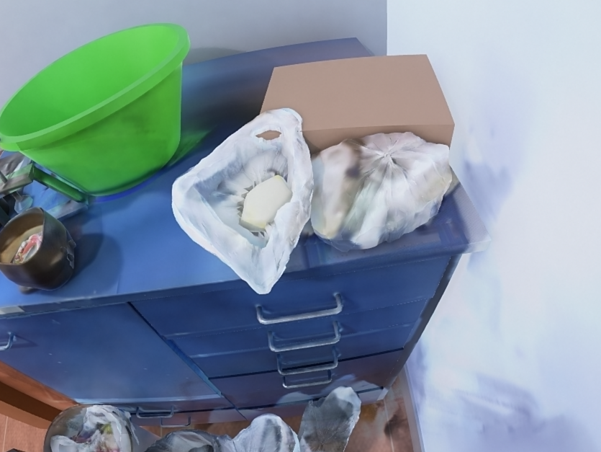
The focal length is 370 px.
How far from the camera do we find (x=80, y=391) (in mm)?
687

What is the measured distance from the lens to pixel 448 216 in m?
0.43

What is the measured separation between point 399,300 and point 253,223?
250 millimetres

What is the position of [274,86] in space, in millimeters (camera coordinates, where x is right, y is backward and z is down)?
(-34, -518, -206)

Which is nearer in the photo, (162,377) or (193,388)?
(162,377)

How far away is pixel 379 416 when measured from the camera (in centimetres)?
107.6

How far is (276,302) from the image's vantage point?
456 mm

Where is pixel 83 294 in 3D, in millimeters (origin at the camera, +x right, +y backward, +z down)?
(-263, -390, 81)

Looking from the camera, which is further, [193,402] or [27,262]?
[193,402]

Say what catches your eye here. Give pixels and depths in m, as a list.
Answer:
- large green round container (106, 131): 0.388 m
- cardboard box (360, 91): 0.490 m
- white plastic bag (213, 218): 0.354 m

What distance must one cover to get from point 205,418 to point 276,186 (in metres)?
0.87

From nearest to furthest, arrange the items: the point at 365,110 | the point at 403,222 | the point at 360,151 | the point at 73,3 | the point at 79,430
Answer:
the point at 403,222, the point at 360,151, the point at 365,110, the point at 73,3, the point at 79,430

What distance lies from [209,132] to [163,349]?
36.2cm

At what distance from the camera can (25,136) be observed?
342 mm

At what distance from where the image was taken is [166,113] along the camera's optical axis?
0.46 m

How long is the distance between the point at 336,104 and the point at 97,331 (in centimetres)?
46.7

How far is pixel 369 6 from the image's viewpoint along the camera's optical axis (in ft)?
2.40

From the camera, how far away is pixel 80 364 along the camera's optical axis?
559 mm
